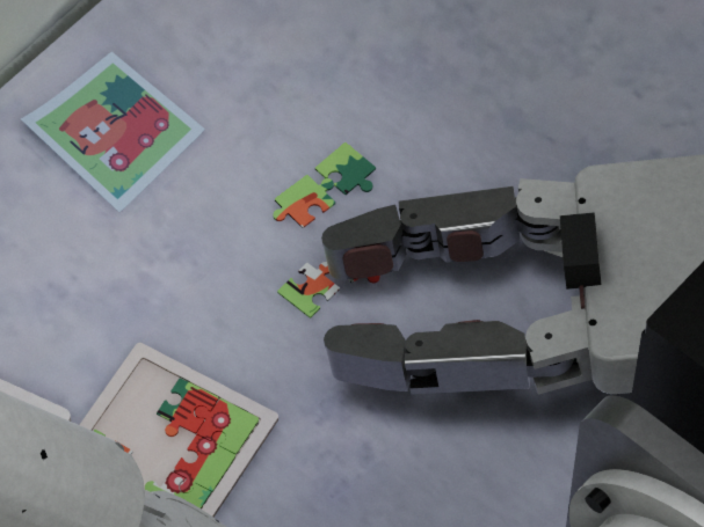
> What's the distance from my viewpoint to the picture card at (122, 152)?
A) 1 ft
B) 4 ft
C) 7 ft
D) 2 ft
C) 7 ft
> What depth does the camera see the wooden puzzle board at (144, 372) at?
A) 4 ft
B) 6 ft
B) 6 ft
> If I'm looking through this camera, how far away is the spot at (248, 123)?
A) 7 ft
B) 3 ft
A) 7 ft
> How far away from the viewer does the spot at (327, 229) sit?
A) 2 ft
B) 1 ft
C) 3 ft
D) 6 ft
D) 6 ft
